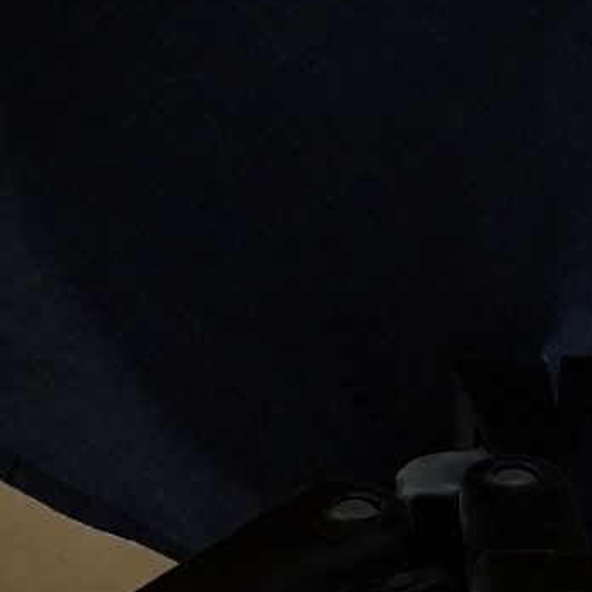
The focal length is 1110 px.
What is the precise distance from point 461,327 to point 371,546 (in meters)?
0.07

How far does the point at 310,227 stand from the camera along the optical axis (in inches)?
7.43

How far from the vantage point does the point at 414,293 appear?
0.18 m

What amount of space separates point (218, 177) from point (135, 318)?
0.03m

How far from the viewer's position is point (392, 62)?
0.18 m

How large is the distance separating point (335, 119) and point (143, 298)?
1.90 inches

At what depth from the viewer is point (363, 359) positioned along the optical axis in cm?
19.3

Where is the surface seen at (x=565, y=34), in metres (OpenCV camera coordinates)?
(0.042, -0.040, 0.172)

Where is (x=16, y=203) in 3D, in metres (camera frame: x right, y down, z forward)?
(-0.051, -0.017, 0.203)

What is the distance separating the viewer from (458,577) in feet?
0.38

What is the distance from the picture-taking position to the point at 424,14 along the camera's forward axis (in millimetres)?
176

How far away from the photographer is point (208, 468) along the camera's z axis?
206 millimetres

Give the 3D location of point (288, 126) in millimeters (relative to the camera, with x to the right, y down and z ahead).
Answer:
(-1, -28, 185)

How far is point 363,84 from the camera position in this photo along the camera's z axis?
18.0 centimetres

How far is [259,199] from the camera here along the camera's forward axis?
190mm

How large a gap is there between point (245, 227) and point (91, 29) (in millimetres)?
44

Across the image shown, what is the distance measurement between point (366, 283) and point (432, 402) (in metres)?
0.02

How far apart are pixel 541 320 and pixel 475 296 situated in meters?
0.01
